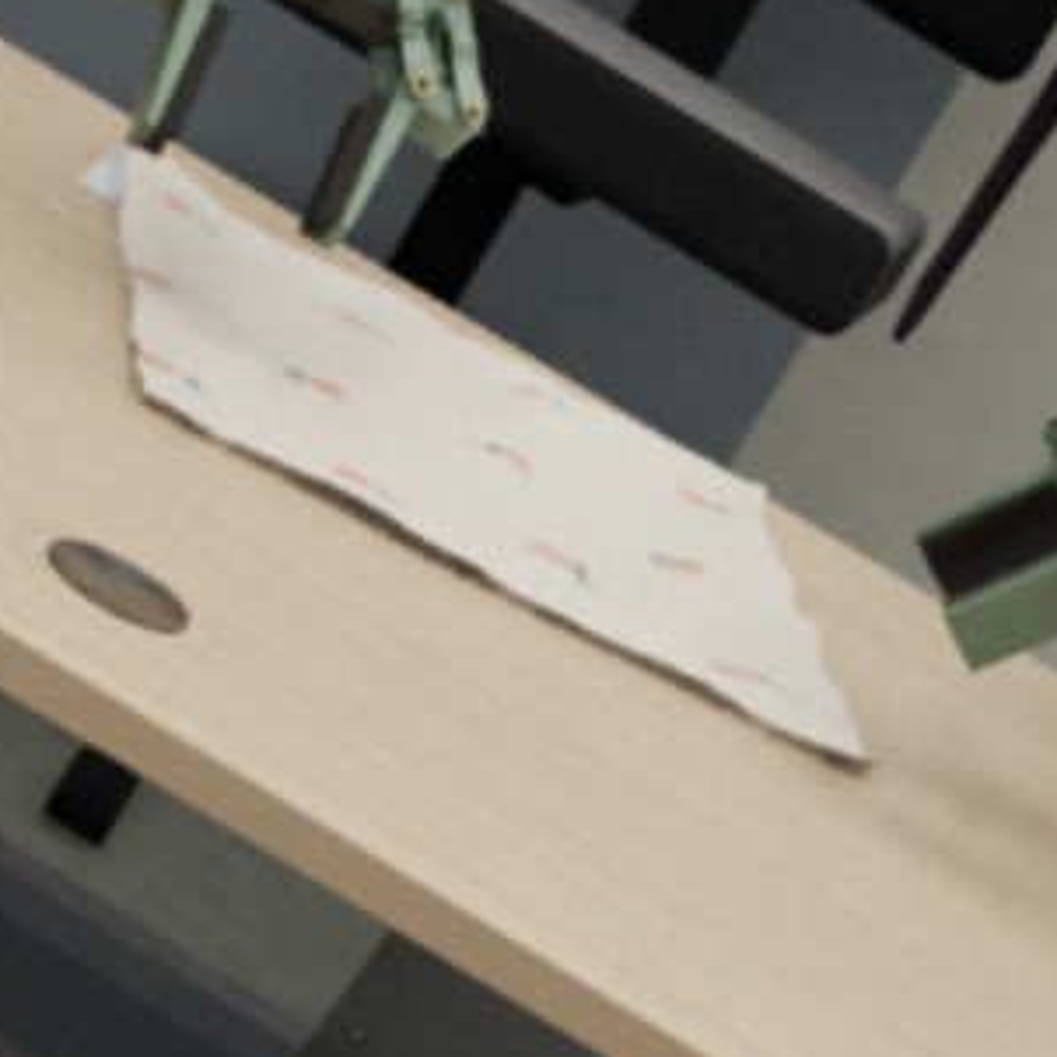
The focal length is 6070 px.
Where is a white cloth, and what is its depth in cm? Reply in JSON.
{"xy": [666, 523], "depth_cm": 213.3}
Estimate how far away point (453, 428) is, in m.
2.101
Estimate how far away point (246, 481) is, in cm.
193.3
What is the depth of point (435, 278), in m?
3.802
